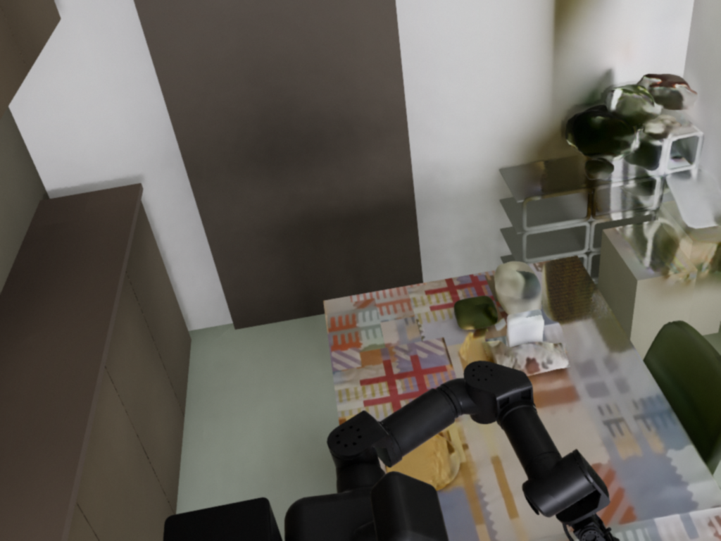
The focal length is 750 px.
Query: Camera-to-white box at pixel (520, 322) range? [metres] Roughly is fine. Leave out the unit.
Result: 2.2
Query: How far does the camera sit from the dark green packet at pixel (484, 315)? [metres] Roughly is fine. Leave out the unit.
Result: 2.4
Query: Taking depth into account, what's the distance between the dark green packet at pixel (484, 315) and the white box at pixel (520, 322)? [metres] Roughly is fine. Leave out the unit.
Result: 0.2
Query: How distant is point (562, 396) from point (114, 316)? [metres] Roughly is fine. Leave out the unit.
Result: 1.4
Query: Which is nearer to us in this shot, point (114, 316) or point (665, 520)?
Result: point (665, 520)
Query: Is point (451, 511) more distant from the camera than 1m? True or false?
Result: True
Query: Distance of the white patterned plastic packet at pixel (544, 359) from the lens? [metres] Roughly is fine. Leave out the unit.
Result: 2.2
